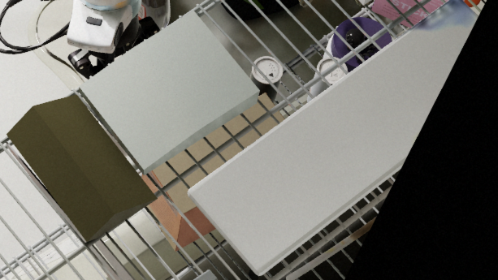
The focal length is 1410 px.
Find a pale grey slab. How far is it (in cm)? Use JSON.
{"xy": [145, 125], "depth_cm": 150.4}
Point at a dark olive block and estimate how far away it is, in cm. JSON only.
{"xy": [116, 191], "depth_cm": 146.8}
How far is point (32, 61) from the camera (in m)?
2.327
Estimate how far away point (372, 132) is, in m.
1.529
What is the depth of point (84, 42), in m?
1.828
